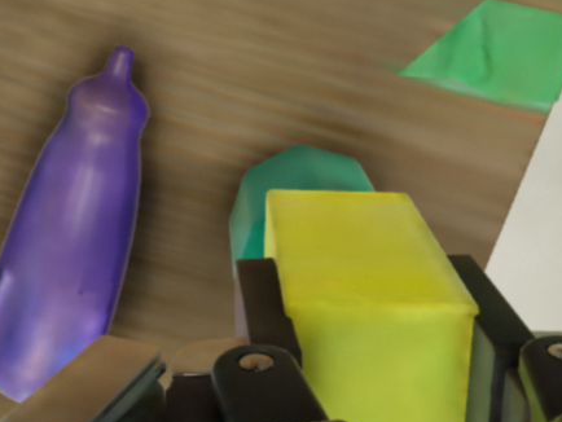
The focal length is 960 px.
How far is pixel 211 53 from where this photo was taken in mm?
239

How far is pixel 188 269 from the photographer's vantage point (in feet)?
0.844

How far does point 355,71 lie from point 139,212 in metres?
0.067

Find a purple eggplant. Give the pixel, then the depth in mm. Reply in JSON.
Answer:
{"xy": [66, 285], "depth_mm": 224}

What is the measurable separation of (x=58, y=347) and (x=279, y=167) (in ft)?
0.225

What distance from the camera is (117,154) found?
0.225 m

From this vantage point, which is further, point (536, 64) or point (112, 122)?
point (536, 64)

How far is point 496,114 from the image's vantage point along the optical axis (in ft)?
0.823

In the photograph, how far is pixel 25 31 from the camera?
9.18 inches

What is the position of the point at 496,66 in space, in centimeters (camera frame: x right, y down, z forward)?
(5.4, -3.7, 24.6)

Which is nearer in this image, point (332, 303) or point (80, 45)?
point (332, 303)

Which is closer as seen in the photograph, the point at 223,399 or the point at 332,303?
the point at 223,399

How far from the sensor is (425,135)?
251 mm

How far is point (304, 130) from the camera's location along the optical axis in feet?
0.812

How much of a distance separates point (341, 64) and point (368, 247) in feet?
0.269

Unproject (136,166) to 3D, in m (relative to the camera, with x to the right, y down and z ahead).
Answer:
(-0.035, -0.011, 0.231)

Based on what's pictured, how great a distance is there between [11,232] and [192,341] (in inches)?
2.44

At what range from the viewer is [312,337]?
151mm
